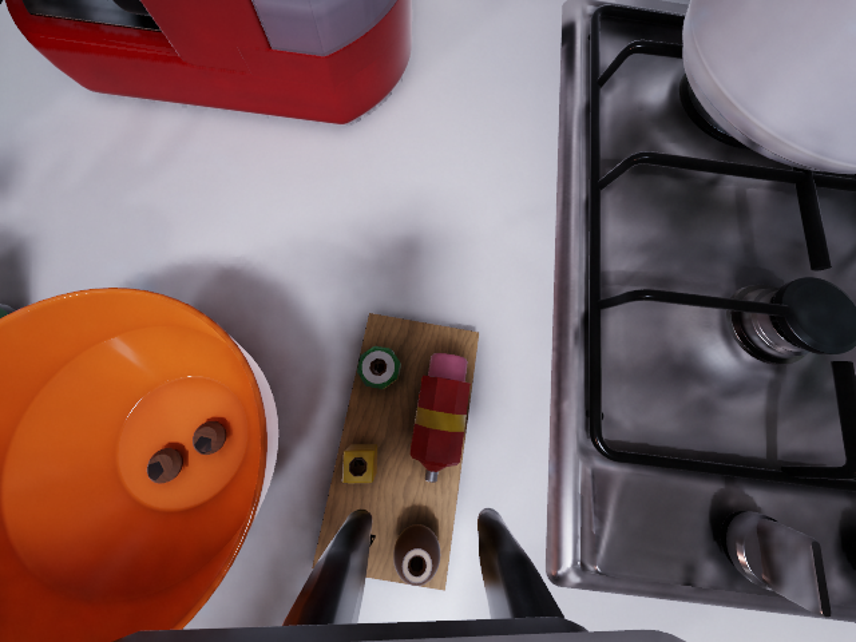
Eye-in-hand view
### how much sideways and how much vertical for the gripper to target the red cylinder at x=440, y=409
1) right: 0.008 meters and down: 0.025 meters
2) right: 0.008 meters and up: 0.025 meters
2

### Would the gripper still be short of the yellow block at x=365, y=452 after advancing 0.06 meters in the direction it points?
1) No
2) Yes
1

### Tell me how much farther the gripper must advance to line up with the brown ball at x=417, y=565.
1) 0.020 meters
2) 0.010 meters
1

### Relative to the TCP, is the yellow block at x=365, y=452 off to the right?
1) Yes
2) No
2

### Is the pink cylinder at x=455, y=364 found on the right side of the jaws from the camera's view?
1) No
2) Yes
2

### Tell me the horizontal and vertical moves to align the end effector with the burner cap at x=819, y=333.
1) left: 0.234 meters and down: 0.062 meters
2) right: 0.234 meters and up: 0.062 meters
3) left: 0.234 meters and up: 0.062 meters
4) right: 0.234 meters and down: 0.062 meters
2

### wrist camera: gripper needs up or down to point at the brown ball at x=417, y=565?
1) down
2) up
1

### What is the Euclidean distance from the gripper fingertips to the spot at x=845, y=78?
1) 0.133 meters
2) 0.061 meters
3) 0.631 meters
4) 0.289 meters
4

